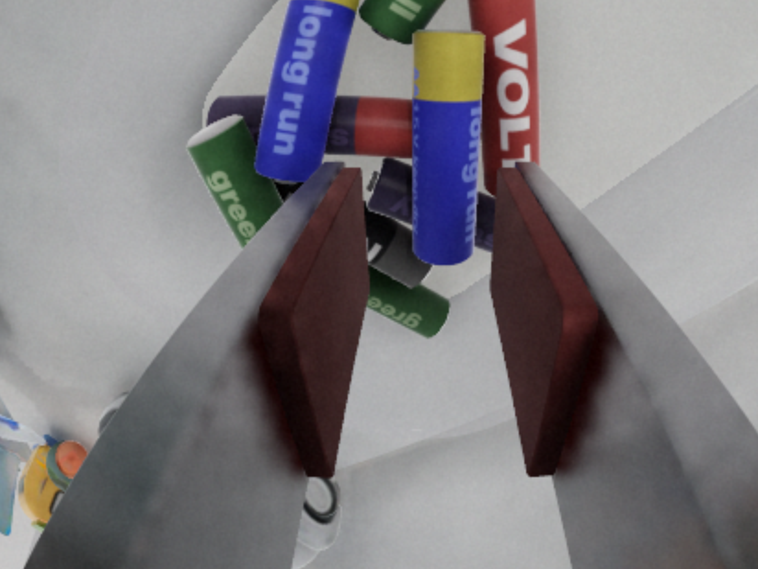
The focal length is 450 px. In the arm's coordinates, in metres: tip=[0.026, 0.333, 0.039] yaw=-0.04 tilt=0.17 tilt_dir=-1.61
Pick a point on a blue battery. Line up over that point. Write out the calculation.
Blue battery: at (442, 183)
Where the gripper would land: (429, 187)
Gap right in the image ≈ 0.002 m
Gap up in the image ≈ 0.001 m
Image right, in the arm's axes = (cos(yaw), sin(yaw)) = (cos(-0.04), sin(-0.04)) = (0.999, -0.040)
Image up, in the arm's axes = (-sin(yaw), cos(yaw)) = (0.040, 0.999)
Move = gap right · image right + gap up · image up = 0.002 · (0.999, -0.040) + 0.001 · (0.040, 0.999) = (0.002, 0.001) m
Target = tip + move = (0.026, 0.333) + (0.002, 0.001) = (0.028, 0.334) m
Length of the move = √(0.002² + 0.001²) = 0.002 m
Lined up already (within 0.02 m)? 0.002 < 0.02, so yes
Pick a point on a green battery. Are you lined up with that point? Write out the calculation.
Green battery: at (405, 2)
Where the gripper would land: (429, 187)
Gap right in the image ≈ -0.005 m
Gap up in the image ≈ 0.035 m
Image right, in the arm's axes = (cos(yaw), sin(yaw)) = (cos(-0.04), sin(-0.04)) = (0.999, -0.040)
Image up, in the arm's axes = (-sin(yaw), cos(yaw)) = (0.040, 0.999)
Move = gap right · image right + gap up · image up = -0.005 · (0.999, -0.040) + 0.035 · (0.040, 0.999) = (-0.004, 0.035) m
Target = tip + move = (0.026, 0.333) + (-0.004, 0.035) = (0.022, 0.368) m
Length of the move = √((-0.004)² + 0.035²) = 0.035 m
Lined up (within 0.02 m)? 0.035 ≥ 0.02, so no
